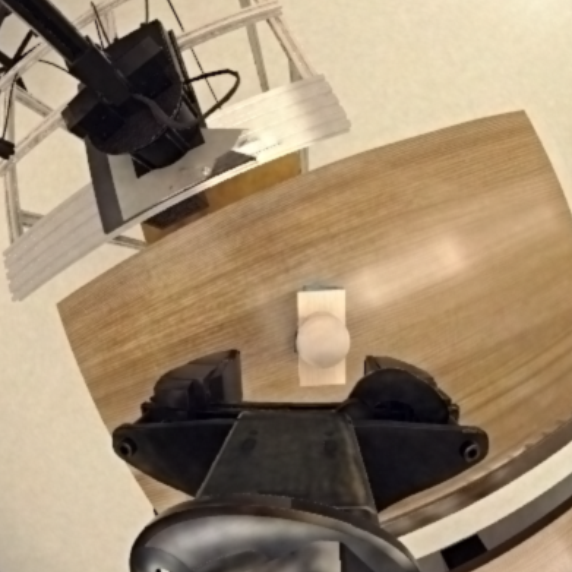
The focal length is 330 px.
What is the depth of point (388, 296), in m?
0.320
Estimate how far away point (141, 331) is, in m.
0.322
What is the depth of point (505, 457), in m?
0.333
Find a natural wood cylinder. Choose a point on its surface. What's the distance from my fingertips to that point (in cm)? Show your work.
Where the fingertips would meet: pixel (301, 379), depth ≈ 13.9 cm
Natural wood cylinder: pixel (322, 348), depth ≈ 17.2 cm
Ahead = object depth - fingertip depth = 17.2 - 13.9 = 3.3 cm
Right of the fingertips ≈ 1.0 cm
Down from the fingertips ≈ -1.0 cm
Total distance = √(ahead² + right² + down²) = √(3.3² + 1.0² + (-1.0)²) = 3.6 cm
